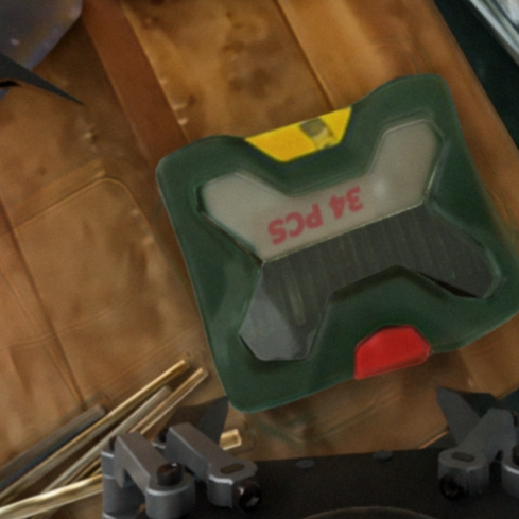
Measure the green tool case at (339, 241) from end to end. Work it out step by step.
Physical size ~ 16.7 cm
Endpoints: (193, 287), (488, 195)
Apparent size = sqrt((488 - 193)**2 + (287 - 195)**2) = 309 px
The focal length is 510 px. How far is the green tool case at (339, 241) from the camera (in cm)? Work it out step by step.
Distance = focal length * physical size / apparent size = 510 * 16.7 / 309 = 27.6 cm
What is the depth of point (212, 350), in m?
0.26
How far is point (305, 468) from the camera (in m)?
0.13
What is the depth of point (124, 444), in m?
0.13
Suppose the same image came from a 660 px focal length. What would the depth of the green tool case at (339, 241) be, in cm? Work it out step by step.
Distance = focal length * physical size / apparent size = 660 * 16.7 / 309 = 35.7 cm
